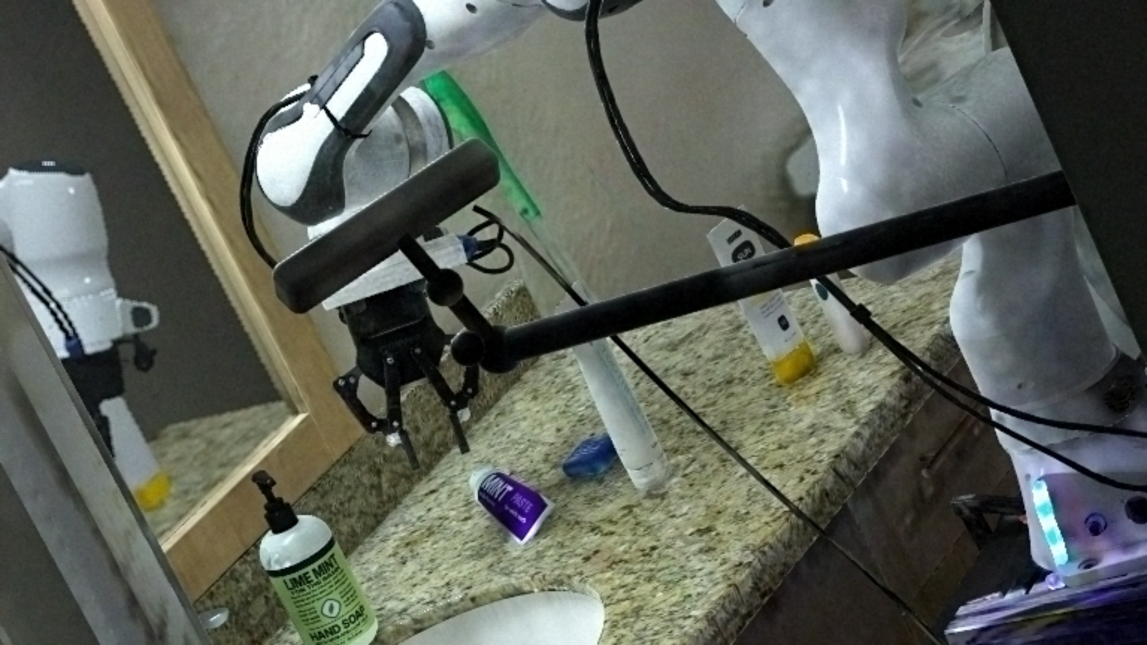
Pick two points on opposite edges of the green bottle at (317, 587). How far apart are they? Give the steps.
Real size: about 6.7 cm
Edges: (283, 605), (351, 570)
Apparent size = sqrt((351 - 283)^2 + (605 - 570)^2) = 76 px
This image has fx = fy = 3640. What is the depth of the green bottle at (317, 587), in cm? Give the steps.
Distance from the camera = focal length * real size / apparent size = 3640 * 6.7 / 76 = 320.9 cm
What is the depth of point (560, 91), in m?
3.88
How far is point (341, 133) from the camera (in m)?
3.07
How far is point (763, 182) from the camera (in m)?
4.15
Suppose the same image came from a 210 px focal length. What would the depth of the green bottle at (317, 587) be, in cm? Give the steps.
Distance from the camera = focal length * real size / apparent size = 210 * 6.7 / 76 = 18.5 cm
